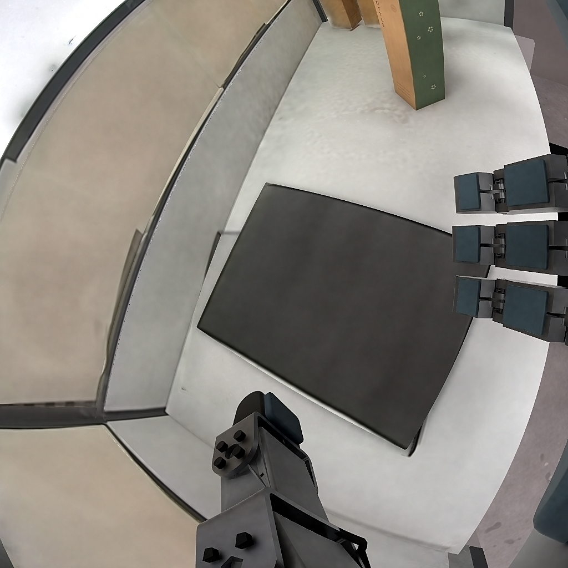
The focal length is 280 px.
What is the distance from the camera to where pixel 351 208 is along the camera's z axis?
366 mm

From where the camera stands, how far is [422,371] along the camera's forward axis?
0.28 m

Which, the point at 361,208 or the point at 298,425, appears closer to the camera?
the point at 298,425

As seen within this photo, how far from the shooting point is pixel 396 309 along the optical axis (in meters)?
0.31

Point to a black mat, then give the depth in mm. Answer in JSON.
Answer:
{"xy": [349, 302], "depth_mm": 336}

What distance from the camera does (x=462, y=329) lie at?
0.27m

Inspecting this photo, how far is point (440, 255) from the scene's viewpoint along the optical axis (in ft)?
0.99

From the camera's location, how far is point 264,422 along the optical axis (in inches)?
3.75

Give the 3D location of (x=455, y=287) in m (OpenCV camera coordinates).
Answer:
(0.114, 0.002, 0.164)

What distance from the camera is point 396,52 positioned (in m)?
0.29

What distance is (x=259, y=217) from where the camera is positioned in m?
0.43

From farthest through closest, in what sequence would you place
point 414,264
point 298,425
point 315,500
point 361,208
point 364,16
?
1. point 364,16
2. point 361,208
3. point 414,264
4. point 298,425
5. point 315,500

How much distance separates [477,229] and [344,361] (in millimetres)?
223

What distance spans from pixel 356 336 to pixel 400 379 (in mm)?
73

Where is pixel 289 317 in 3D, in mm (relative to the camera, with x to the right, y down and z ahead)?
(8, 43, 364)

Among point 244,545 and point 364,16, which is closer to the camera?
point 244,545

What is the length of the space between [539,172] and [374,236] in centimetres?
25.4
